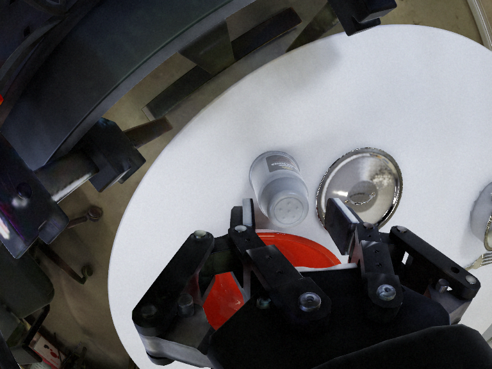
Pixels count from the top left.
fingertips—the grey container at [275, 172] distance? The grey container at [275, 172] lies roughly 0.028 m from the fingertips.
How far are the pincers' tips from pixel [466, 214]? The gap from the gripper tips to pixel [466, 214] is around 0.283 m.
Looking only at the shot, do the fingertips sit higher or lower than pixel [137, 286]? In the shot, the fingertips appear higher than pixel [137, 286].
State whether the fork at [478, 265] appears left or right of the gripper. For alignment with the fork at [478, 265], the direction of travel is right.
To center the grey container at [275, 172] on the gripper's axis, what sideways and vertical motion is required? The alignment correction needed for the grey container at [275, 172] in the gripper's own frame is 0.008 m to the left and 0.020 m up.
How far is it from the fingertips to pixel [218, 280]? Pixel [218, 280] lies roughly 0.141 m from the fingertips.
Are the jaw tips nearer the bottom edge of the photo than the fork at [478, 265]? No.
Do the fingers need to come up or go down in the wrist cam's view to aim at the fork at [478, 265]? For pointing at the fork at [478, 265], the required shift in the wrist image is down.
